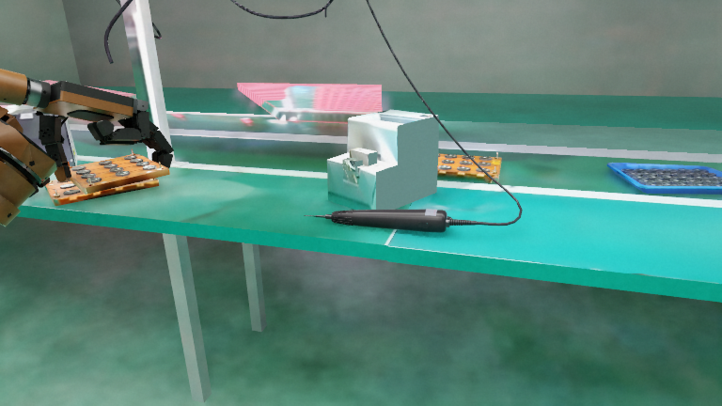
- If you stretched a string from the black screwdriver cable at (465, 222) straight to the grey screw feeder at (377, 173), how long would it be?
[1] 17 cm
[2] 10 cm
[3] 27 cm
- 1
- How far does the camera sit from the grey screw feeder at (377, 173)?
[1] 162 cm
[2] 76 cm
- 2
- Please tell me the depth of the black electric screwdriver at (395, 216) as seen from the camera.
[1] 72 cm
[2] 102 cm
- 1
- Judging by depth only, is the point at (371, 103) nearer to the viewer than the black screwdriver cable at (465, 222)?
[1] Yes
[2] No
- 2
